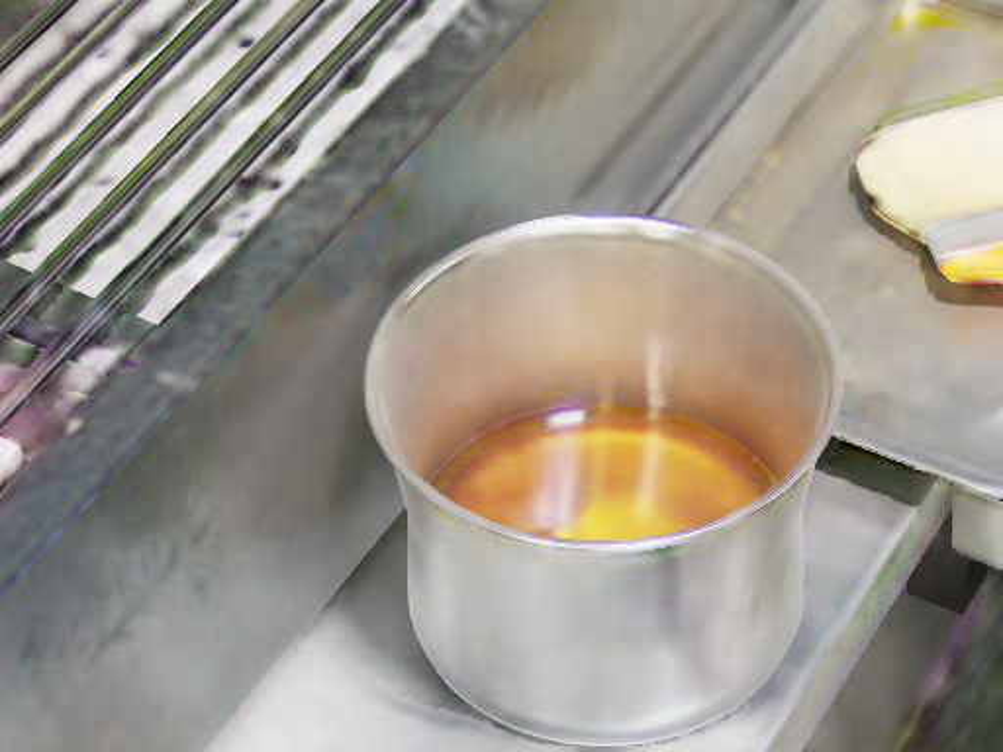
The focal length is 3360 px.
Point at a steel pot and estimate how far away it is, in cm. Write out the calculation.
Pixel: (633, 561)
Opposite edges: (567, 215), (680, 734)
Span in pixels = √((680 - 567)² + (734 - 215)²) = 531 px
True span ≈ 16.2 cm
Distance from the camera = focal length · true span / span in pixels = 3360 · 16.2 / 531 = 102.5 cm
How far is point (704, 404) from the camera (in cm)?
105.7
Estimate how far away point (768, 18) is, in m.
1.21
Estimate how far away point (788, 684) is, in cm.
102.2
